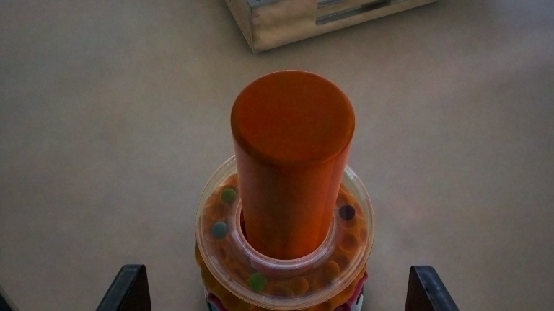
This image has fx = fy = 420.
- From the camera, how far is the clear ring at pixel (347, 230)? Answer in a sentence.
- The range from the camera to the clear ring at pixel (347, 230) is 185 mm.
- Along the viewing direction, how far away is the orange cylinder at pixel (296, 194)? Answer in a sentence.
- The z-distance from the camera to the orange cylinder at pixel (296, 194) is 137 mm.
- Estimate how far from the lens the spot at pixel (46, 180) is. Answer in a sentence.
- The spot at pixel (46, 180) lies at roughly 341 mm from the camera.
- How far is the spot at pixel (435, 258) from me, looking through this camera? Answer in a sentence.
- Relative to the camera, the spot at pixel (435, 258) sits at a depth of 307 mm.
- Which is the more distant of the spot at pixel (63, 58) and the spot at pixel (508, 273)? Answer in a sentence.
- Between the spot at pixel (63, 58) and the spot at pixel (508, 273), the one lying at greater depth is the spot at pixel (63, 58).
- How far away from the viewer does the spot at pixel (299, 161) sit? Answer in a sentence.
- The spot at pixel (299, 161) lies at roughly 123 mm from the camera.
